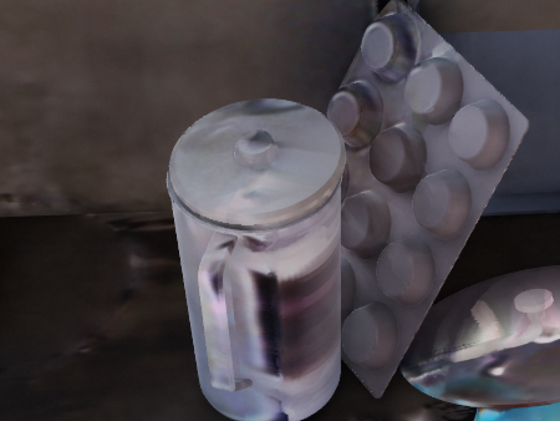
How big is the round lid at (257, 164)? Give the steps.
Actual size ≈ 15.8 cm
Edge pixels: (169, 164), (345, 164)
Size in pixels = 345 - 169 = 176 px
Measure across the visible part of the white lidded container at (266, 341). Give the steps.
Actual size ≈ 14.3 cm
Edge pixels: (186, 297), (340, 298)
Size in pixels = √((340 - 186)² + (298 - 297)²) = 154 px
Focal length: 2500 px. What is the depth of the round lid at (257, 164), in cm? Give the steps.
Depth = focal length · actual size / size in pixels = 2500 · 15.8 / 176 = 224.4 cm
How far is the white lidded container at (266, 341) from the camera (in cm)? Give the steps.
Depth = focal length · actual size / size in pixels = 2500 · 14.3 / 154 = 232.1 cm
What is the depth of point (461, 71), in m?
2.33
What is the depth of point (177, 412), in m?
2.39
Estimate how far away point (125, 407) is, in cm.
239.8
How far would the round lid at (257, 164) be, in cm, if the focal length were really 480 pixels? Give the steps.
Depth = focal length · actual size / size in pixels = 480 · 15.8 / 176 = 43.1 cm
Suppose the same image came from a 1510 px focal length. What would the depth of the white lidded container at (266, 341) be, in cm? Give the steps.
Depth = focal length · actual size / size in pixels = 1510 · 14.3 / 154 = 140.2 cm
